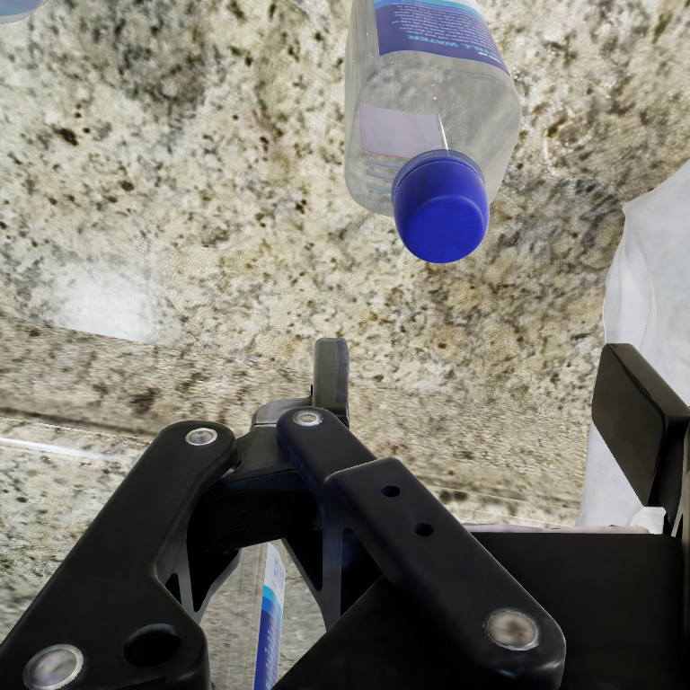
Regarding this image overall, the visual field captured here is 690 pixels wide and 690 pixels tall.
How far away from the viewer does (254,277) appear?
1.492 ft

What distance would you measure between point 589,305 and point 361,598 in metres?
0.426

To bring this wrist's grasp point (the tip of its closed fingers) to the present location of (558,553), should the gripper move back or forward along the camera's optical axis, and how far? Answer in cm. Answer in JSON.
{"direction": "back", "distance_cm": 7.9}

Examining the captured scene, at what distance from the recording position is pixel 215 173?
0.400 metres

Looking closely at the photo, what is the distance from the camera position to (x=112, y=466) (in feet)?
1.355

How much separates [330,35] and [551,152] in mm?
145

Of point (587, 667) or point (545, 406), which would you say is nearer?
point (587, 667)

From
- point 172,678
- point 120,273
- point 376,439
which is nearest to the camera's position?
point 172,678

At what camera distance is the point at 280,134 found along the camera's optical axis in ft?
1.255

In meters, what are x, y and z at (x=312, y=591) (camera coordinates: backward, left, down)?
(-0.115, 0.006, 0.043)

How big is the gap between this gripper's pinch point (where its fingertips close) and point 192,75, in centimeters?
26.7

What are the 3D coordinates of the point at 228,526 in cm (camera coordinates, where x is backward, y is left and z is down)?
(-11.7, 2.0, 3.2)

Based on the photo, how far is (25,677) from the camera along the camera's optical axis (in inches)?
2.77

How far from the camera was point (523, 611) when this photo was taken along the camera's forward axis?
0.074 meters

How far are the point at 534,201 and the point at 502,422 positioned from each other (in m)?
0.197

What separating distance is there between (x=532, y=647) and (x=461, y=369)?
17.86 inches

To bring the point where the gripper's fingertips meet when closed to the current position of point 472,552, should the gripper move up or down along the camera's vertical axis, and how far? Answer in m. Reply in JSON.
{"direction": "down", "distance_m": 0.020}

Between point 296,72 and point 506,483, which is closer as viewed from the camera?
point 296,72

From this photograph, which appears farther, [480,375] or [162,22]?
[480,375]

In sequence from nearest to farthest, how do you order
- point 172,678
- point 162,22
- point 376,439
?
point 172,678 → point 162,22 → point 376,439

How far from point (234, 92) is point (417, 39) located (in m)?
0.153

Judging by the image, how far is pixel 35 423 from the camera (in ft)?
1.349

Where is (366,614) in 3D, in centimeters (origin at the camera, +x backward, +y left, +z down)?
(-8.2, -0.3, 3.4)

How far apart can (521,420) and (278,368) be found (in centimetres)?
20.5

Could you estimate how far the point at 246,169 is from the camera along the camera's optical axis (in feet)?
1.306

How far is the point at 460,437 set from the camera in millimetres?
514

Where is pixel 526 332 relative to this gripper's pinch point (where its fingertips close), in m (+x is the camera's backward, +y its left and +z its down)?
(-0.319, -0.103, -0.015)
